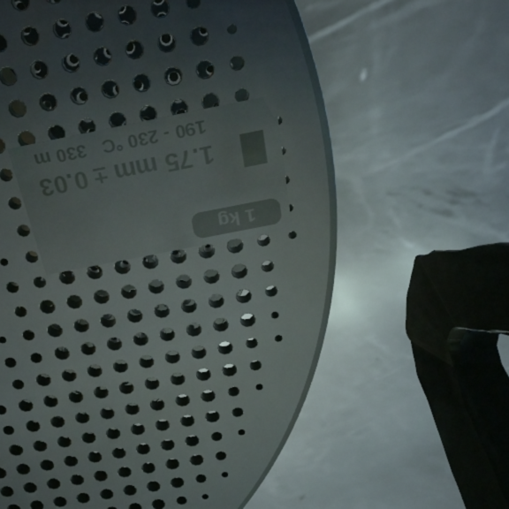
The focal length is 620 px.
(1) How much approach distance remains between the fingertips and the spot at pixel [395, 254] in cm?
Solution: 7.6 centimeters
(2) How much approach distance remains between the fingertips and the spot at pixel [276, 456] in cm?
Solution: 0.7 centimeters
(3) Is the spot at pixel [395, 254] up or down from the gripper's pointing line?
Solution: down
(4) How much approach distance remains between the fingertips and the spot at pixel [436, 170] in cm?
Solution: 7.5 centimeters
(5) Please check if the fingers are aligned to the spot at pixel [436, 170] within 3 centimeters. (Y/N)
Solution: N
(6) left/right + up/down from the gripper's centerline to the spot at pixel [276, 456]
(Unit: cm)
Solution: 2.8 centimeters right; 3.6 centimeters down
